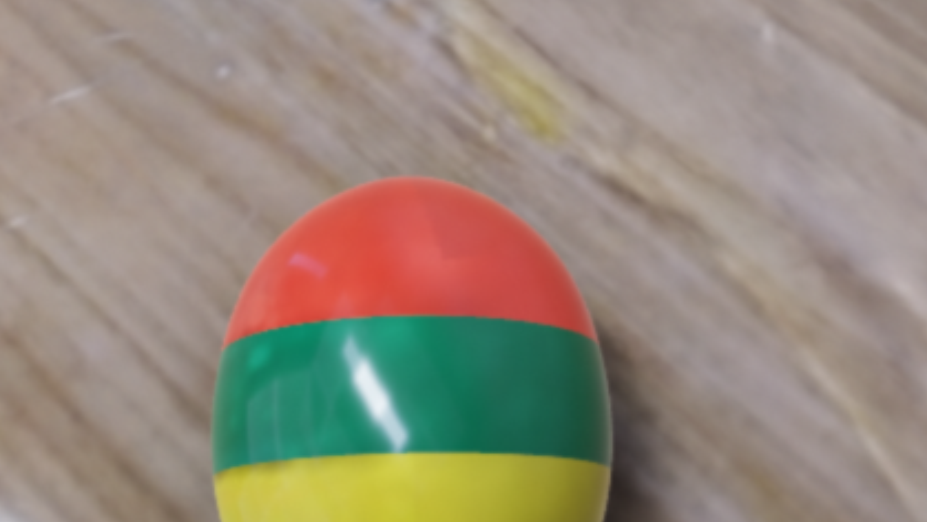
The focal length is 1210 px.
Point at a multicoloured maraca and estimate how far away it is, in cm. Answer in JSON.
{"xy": [461, 434], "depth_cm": 14.7}
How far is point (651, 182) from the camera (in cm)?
22.3
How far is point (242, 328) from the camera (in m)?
0.164
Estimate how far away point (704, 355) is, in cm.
20.7
